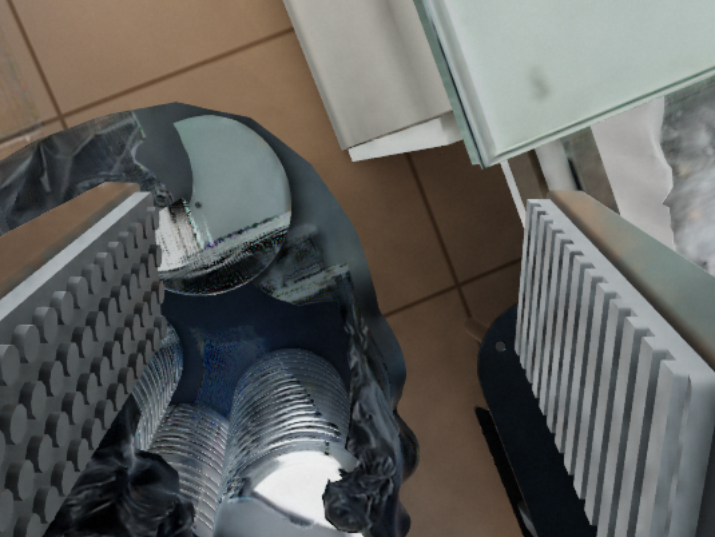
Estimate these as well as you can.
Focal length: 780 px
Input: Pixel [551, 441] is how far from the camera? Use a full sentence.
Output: Pixel [551, 441] sits 0.853 meters from the camera.
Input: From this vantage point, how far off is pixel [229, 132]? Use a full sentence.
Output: The camera depth at pixel [229, 132] is 0.629 meters.
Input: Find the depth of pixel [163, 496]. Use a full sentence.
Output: By my estimate, pixel [163, 496] is 0.589 meters from the camera.
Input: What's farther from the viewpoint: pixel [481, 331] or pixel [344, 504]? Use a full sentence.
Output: Between pixel [481, 331] and pixel [344, 504], the object deeper in the scene is pixel [481, 331].
